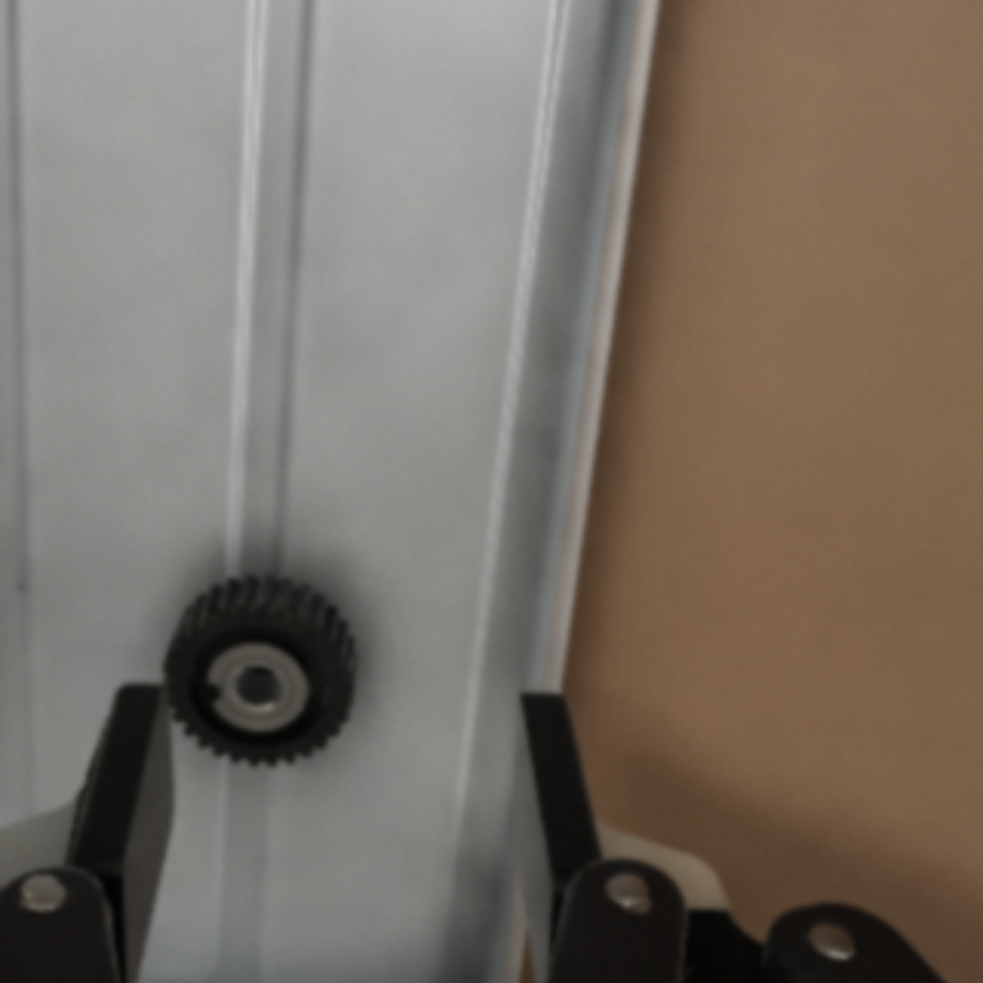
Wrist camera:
The breadth of the black gear at (296,723) is about 32 millimetres.
